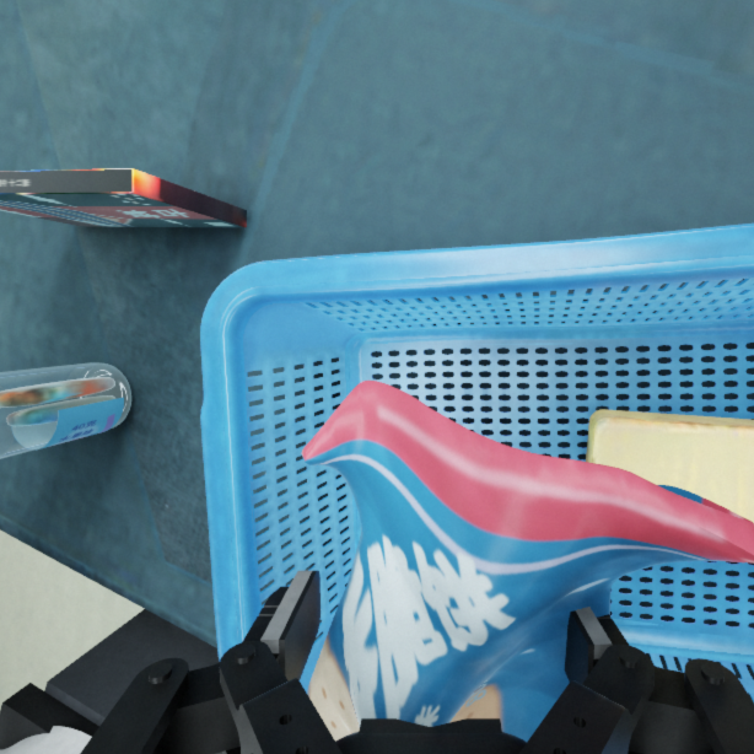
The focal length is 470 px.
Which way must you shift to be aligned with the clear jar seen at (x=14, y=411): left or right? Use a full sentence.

With the gripper as reference, the clear jar seen at (x=14, y=411) sits to the left.

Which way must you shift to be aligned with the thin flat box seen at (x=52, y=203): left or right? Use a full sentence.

With the gripper as reference, the thin flat box seen at (x=52, y=203) sits to the left.

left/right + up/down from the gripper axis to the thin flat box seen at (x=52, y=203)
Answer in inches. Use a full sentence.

The gripper should go 8.8 in to the left and 6.4 in up.

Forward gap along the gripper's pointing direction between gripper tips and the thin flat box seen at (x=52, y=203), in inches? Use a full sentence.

Along the tool axis, the thin flat box seen at (x=52, y=203) sits beyond the tool tip by 4.5 in.

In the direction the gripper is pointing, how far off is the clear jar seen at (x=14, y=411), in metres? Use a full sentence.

The approach depth from the fingertips to the clear jar seen at (x=14, y=411) is about 0.106 m.

